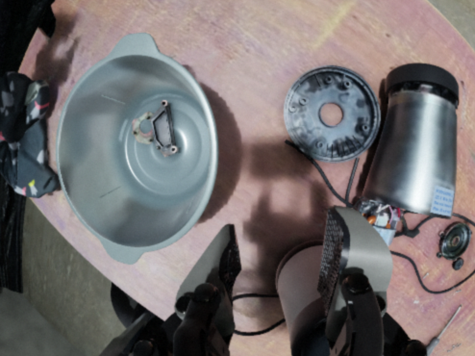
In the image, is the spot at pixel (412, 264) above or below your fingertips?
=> The spot at pixel (412, 264) appears below the fingertips in the image.
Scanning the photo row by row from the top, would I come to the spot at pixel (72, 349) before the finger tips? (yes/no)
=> No.
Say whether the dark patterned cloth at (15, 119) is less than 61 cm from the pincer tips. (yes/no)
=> yes
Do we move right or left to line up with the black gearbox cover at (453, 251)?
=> The black gearbox cover at (453, 251)? right.
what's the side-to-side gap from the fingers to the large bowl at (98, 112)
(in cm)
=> From here, 19.4 cm left.
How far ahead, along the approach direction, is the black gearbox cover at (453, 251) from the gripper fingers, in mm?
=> 90 mm in the pointing direction.
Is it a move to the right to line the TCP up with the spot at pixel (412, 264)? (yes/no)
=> yes
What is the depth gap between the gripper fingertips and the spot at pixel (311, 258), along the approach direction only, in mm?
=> Estimated 66 mm.
